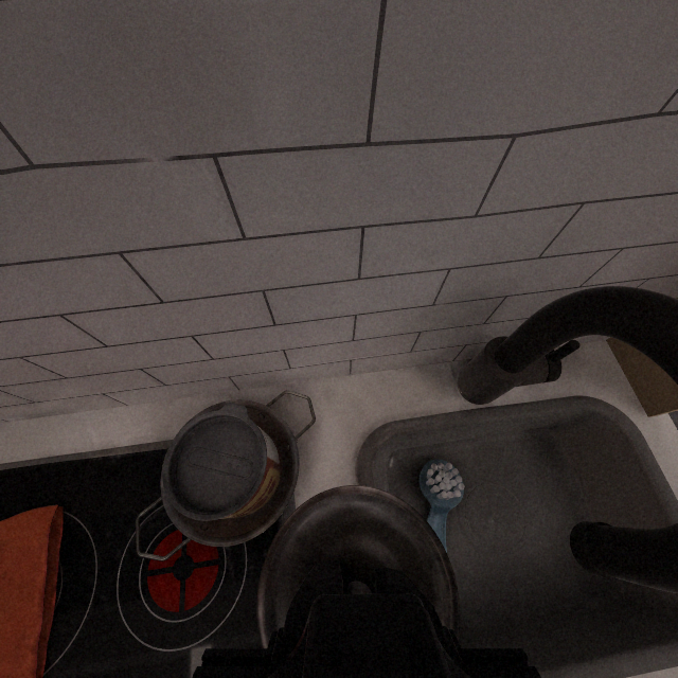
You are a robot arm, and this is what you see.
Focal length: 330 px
The metal pan at x=264, y=415: how do the jaws need to move on all three axes to get there in metres?
Answer:
0.066 to the left, 0.057 up, 0.115 forward
From the jaws, how far left or right is the blue brush at x=438, y=481 in metres?
Answer:
0.083 to the right
Based on this wrist cam shot, is the can at x=269, y=481 left of where the TCP is now? Yes or no?
Answer:
Yes.
How far off is the tap lever at x=555, y=369 from whoever took this picture in metres? Digits only.
Answer:
0.258
Homework: in the wrist camera image, how far above or below the gripper axis is the tap lever at x=555, y=369 in metres?
Answer:
0.094 up
